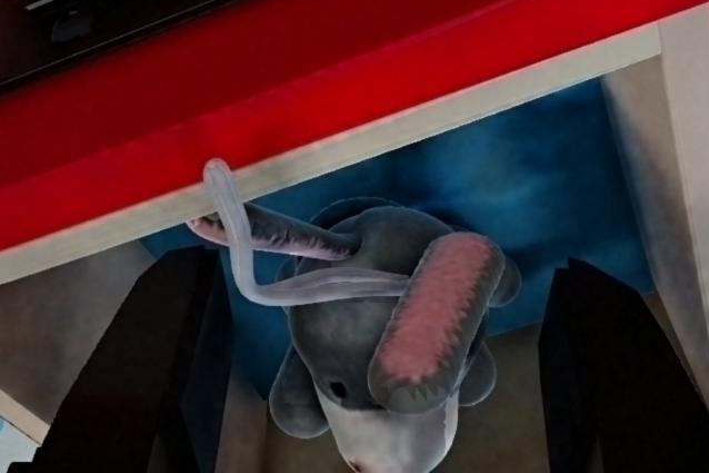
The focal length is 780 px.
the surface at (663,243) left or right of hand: right
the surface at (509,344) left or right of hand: right
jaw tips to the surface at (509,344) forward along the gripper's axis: 29mm
